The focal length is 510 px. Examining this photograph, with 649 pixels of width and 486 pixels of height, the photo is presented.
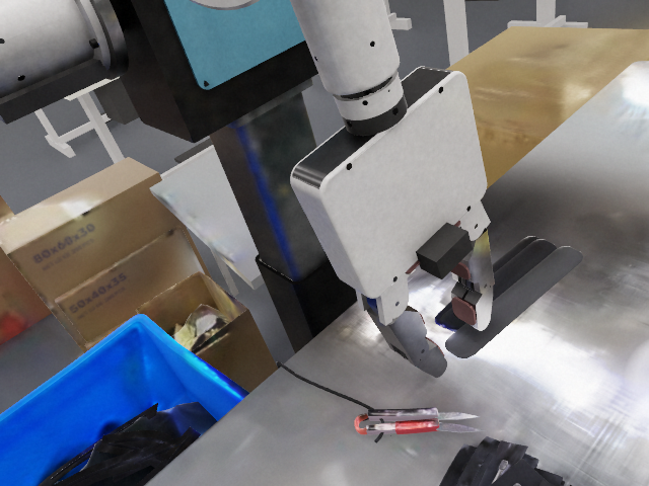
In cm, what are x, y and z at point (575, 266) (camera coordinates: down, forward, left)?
(2.9, 62.3, -30.5)

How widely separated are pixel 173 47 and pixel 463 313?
45.2 cm

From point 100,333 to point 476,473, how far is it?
1.78m

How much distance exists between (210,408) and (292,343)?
27.5 centimetres

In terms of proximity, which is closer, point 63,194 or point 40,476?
point 40,476

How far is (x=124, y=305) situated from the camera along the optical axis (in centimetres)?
195.6

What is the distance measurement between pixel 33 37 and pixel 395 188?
0.42 m

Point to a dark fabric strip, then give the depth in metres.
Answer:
(566, 261), 0.630 metres

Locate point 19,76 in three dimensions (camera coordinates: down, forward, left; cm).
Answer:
(-17.8, 54.7, 32.4)

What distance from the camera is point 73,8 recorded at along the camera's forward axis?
0.55m

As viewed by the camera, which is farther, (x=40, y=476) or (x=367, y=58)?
(x=40, y=476)

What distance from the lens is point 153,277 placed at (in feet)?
6.56

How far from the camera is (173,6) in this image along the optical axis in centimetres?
58.7

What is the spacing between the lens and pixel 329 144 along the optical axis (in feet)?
1.22

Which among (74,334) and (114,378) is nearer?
(114,378)

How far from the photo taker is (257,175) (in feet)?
2.54

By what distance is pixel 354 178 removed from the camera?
0.36m

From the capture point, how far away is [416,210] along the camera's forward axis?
16.11 inches
